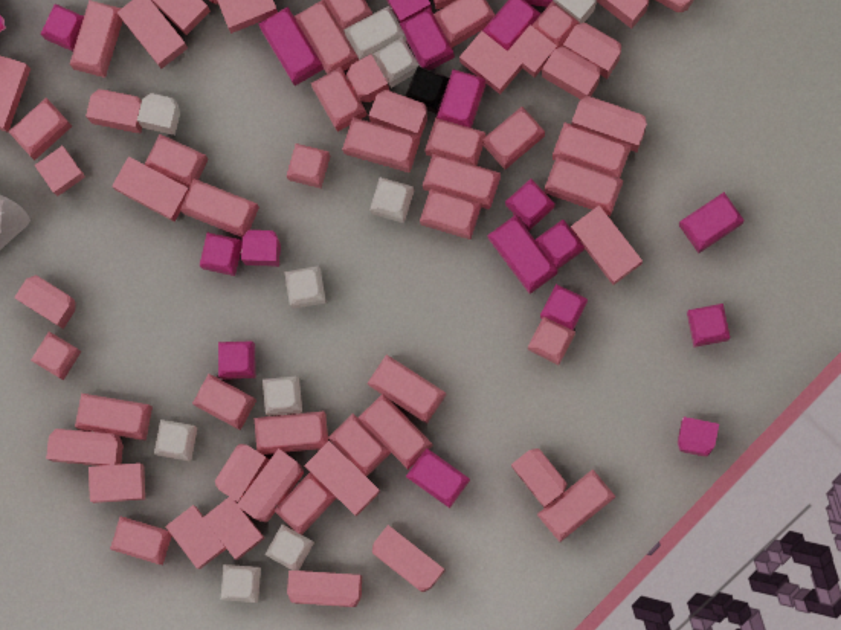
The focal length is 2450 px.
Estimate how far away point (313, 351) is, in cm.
57.9
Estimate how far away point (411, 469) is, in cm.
56.7
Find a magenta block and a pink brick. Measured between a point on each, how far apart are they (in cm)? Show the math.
Magenta block: at (452, 479), depth: about 56.4 cm
Pink brick: at (541, 487), depth: about 56.0 cm
Difference in the image plane: about 2.0 cm
Depth difference = 56.4 - 56.0 = 0.4 cm
Distance = sqrt(difference in the image plane^2 + depth difference^2) = sqrt(2.0^2 + 0.4^2) = 2.0 cm
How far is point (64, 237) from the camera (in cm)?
59.0
